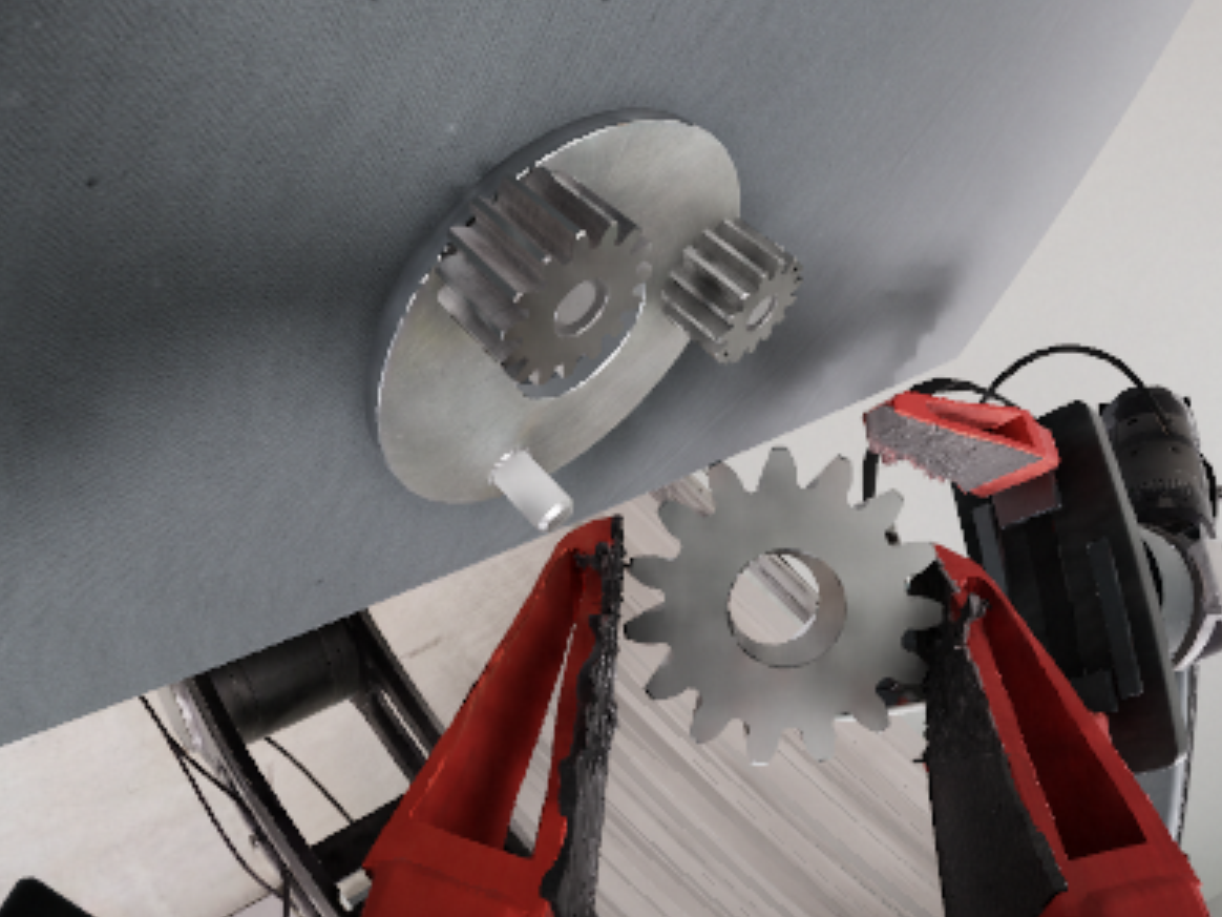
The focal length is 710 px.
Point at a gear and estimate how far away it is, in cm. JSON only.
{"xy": [848, 575], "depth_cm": 8.8}
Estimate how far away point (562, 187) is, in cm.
14.0
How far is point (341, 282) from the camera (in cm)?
13.4
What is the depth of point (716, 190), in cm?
20.8
